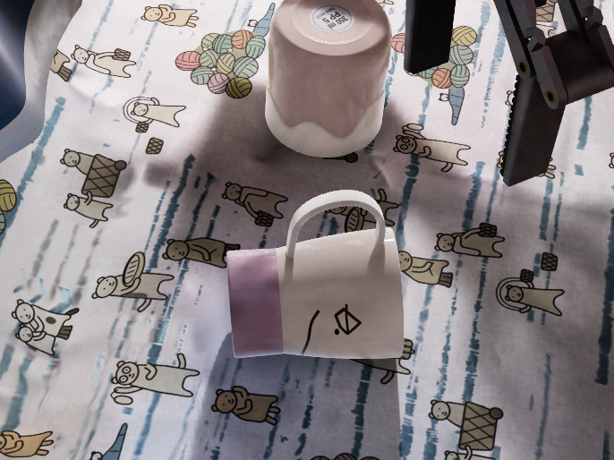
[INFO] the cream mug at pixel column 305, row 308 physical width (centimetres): 10
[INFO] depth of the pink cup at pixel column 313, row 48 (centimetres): 93
